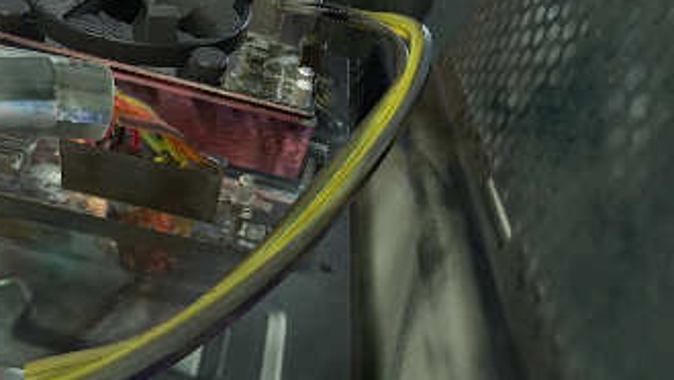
Question: What depth would a depth sensor at the camera report for pixel (421, 168) in mm? Digits only.
Answer: 204

Question: Distance from camera: which is greater, pixel (536, 64) or pixel (552, 280)?
Answer: pixel (536, 64)

Question: Which one is farther, camera-wise: pixel (346, 289) or pixel (662, 41)?
Answer: pixel (346, 289)

Question: In three-dimensional space, how far apart are pixel (421, 168) and pixel (487, 203) in mm? Digits only.
Answer: 34

Question: How far is pixel (536, 64) to pixel (346, 289) in mm? Digits only.
Answer: 97

